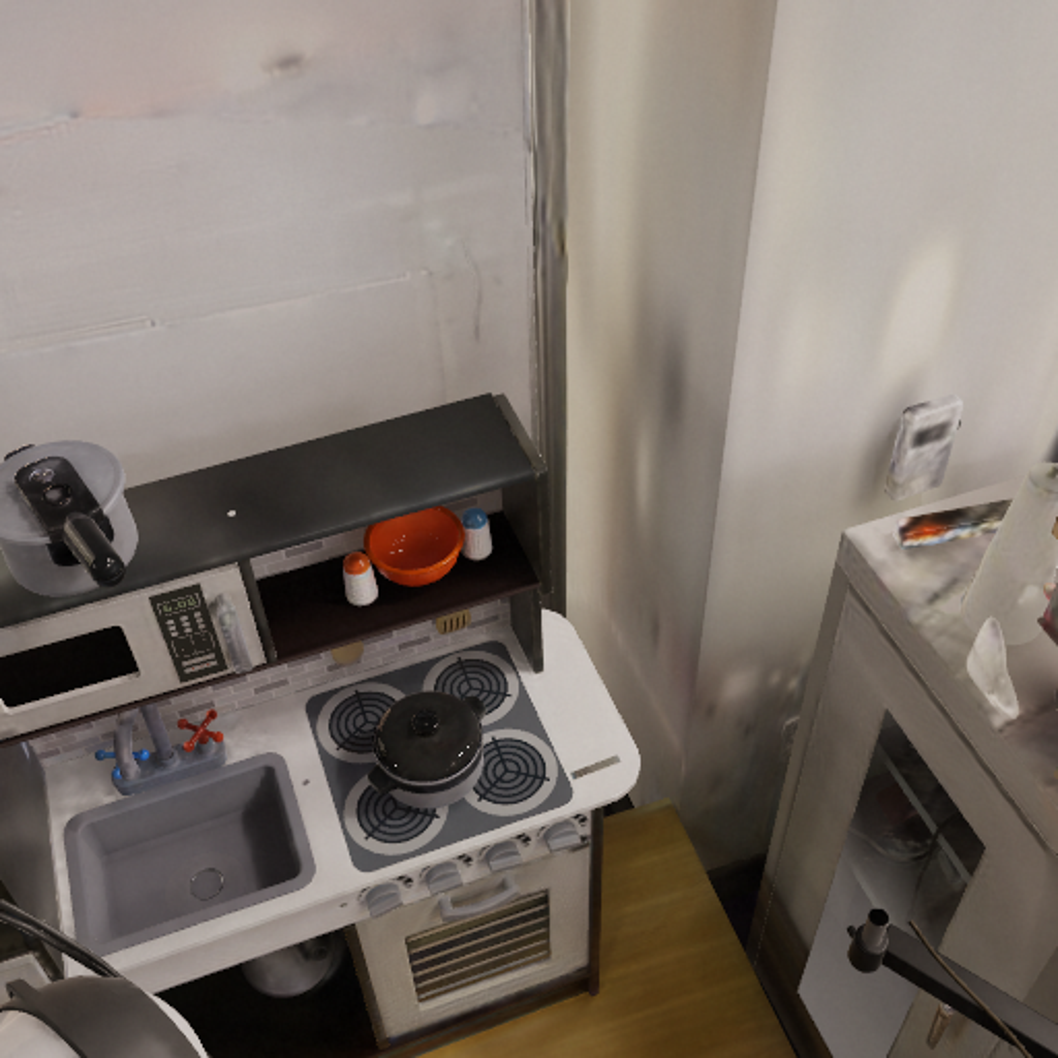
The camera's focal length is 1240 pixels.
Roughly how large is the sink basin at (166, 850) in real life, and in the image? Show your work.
Real span ≈ 25.5 cm
Edge pixels: (70, 891), (301, 814)
Span in the image = √((301 - 70)² + (891 - 814)²) = 243 px
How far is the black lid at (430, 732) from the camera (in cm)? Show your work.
Real span ≈ 11.7 cm
Edge pixels: (390, 773), (463, 700)
Span in the image = √((463 - 390)² + (773 - 700)²) = 103 px
Depth = focal length · real span / span in the image = 1240 · 11.7 / 103 = 140.9 cm
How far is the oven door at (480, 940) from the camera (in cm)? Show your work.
Real span ≈ 28.7 cm
Edge pixels: (372, 979), (588, 903)
Span in the image = √((588 - 372)² + (979 - 903)²) = 229 px
Depth = focal length · real span / span in the image = 1240 · 28.7 / 229 = 155.4 cm
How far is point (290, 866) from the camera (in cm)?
143.0
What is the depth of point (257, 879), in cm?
142.0
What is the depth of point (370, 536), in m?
1.344
